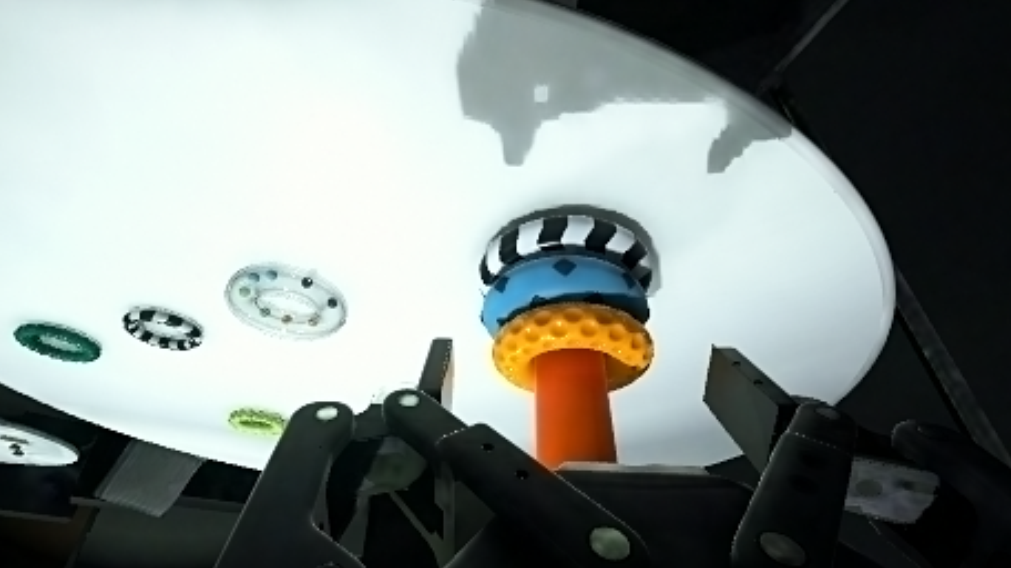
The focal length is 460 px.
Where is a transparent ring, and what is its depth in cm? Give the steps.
Location: (273, 280)
Opposite edges: (228, 282), (345, 322)
Span in the image = √((345 - 228)² + (322 - 282)²) = 124 px
Physical span ≈ 8.1 cm
Depth = focal length · physical span / span in the image = 460 · 8.1 / 124 = 30.0 cm
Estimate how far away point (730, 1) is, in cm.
115.1
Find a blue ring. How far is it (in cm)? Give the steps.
Location: (537, 276)
Opposite edges: (483, 300), (642, 286)
Span in the image = √((642 - 483)² + (300 - 286)²) = 160 px
Physical span ≈ 8.7 cm
Depth = focal length · physical span / span in the image = 460 · 8.7 / 160 = 25.0 cm
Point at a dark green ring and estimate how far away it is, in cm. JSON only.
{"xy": [36, 329], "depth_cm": 40.0}
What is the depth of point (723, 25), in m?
1.199
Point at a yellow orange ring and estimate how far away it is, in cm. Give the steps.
Location: (617, 331)
Opposite edges: (492, 347), (653, 347)
Span in the image = 653 - 492 = 161 px
Physical span ≈ 8.4 cm
Depth = focal length · physical span / span in the image = 460 · 8.4 / 161 = 24.0 cm
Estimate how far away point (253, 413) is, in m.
0.559
